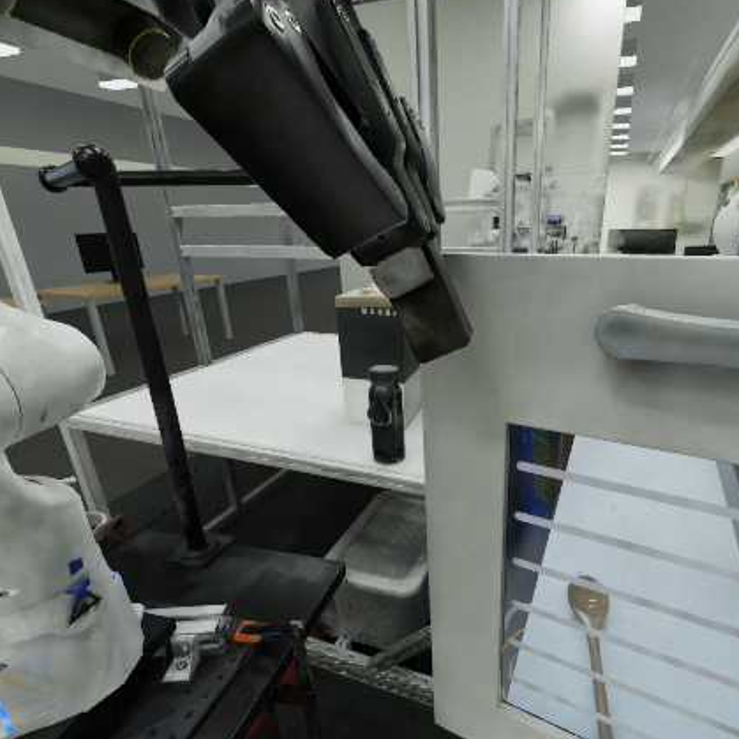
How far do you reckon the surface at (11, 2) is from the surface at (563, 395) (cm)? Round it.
About 23 centimeters, straight-line.
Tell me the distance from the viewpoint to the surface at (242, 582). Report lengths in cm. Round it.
About 77 centimeters from the camera.
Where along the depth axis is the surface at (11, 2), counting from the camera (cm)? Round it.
I'd estimate 17 centimeters.
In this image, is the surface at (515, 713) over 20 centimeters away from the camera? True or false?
true
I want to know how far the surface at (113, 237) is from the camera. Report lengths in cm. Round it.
Its depth is about 70 centimeters.
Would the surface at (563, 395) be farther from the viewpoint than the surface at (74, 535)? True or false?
false
